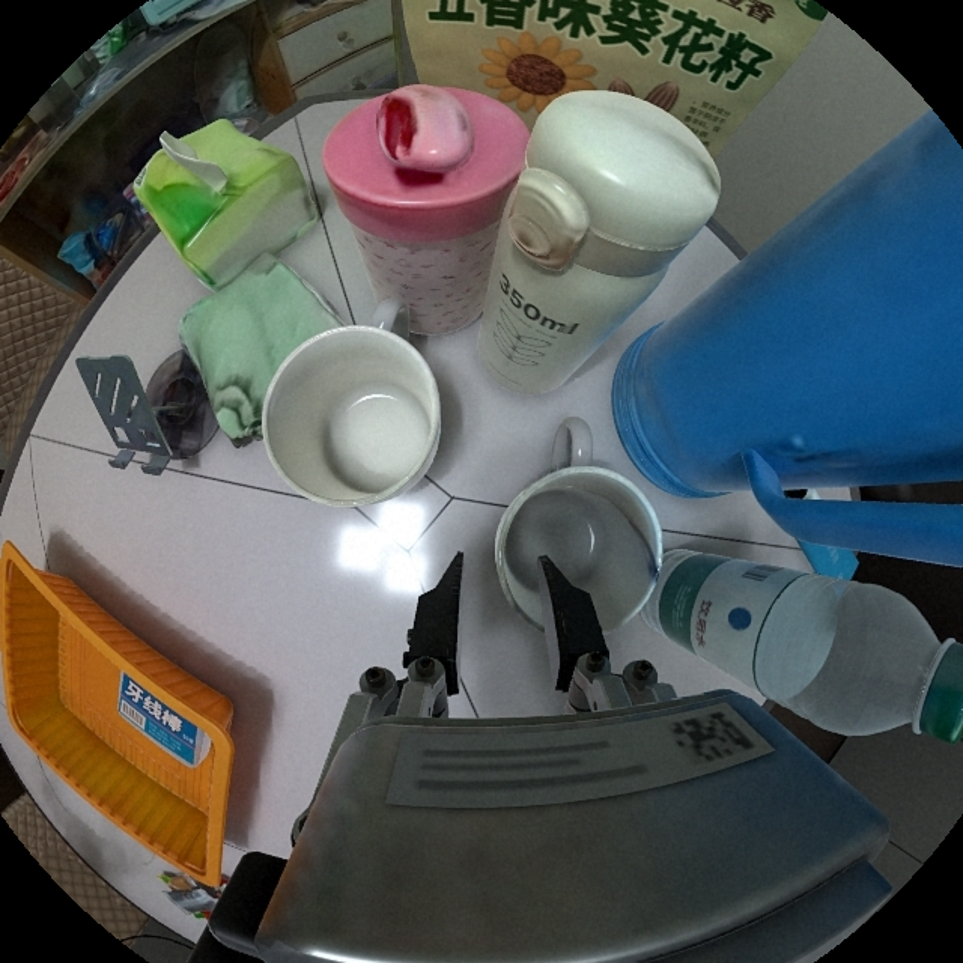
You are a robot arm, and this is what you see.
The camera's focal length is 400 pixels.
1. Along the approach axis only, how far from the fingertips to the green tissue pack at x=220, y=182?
7 centimeters
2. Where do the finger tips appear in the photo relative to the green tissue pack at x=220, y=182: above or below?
below
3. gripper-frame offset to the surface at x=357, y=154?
left 6 centimeters, up 16 centimeters, forward 2 centimeters
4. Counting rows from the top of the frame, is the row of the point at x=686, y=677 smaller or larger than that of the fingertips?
larger
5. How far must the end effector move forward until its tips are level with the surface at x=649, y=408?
7 centimeters
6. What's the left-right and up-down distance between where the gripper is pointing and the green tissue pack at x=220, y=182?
left 16 centimeters, up 19 centimeters
